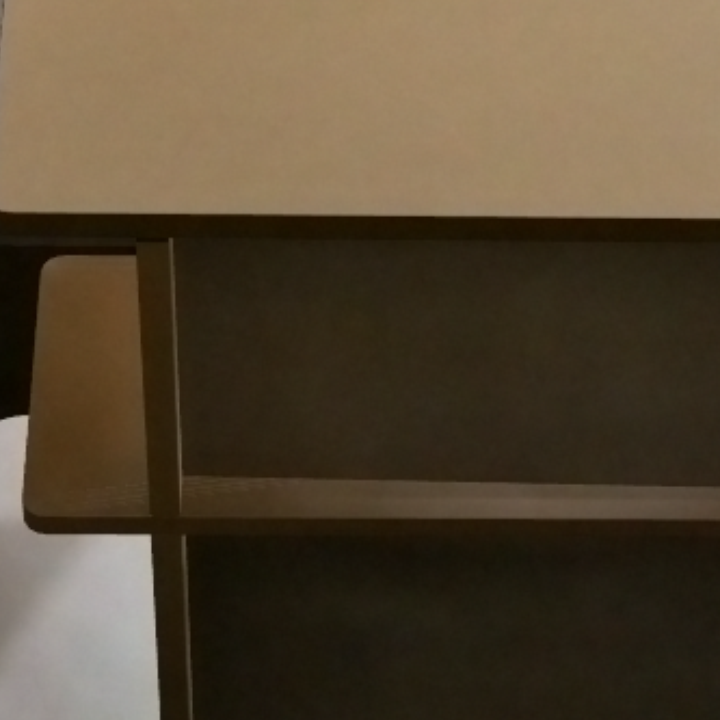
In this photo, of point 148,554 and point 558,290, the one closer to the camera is point 558,290.
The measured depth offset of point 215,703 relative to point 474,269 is 16.6 centimetres.
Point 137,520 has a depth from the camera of 114.4 centimetres.
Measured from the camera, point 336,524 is 114.6 centimetres away.
